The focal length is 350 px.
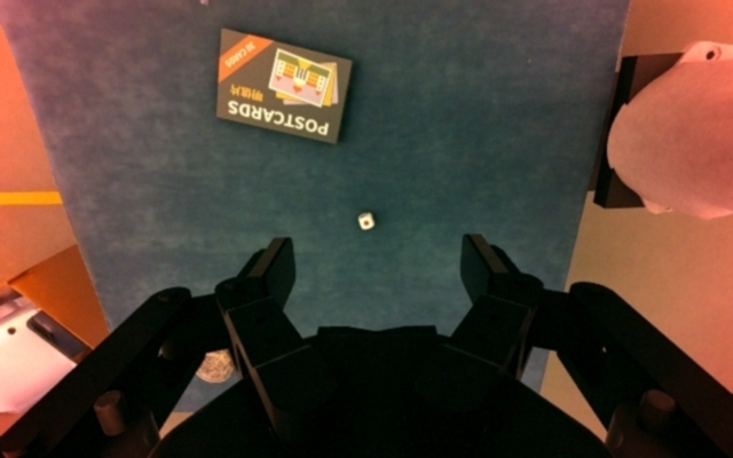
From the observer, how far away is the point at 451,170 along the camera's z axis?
1.463 ft

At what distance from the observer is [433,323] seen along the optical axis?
53.8 centimetres

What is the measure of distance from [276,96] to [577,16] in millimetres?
340

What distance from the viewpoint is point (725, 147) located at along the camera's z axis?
0.285m

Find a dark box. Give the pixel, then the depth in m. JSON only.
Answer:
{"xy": [291, 84], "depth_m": 0.398}

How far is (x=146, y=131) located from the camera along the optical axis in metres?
0.442

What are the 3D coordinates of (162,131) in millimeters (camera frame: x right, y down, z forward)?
(-257, -123, 441)

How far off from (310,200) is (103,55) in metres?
0.291

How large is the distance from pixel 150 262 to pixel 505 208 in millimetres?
509

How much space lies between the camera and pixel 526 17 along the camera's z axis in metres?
0.379

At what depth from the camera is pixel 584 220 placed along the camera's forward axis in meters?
1.218

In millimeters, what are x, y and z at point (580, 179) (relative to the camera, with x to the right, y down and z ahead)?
(270, -63, 444)

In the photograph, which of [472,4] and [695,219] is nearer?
[472,4]

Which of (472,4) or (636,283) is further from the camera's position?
(636,283)

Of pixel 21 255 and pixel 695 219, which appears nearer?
pixel 695 219

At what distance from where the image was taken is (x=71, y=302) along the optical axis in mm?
1105

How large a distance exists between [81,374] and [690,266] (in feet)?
5.634

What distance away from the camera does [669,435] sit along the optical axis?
0.068 meters
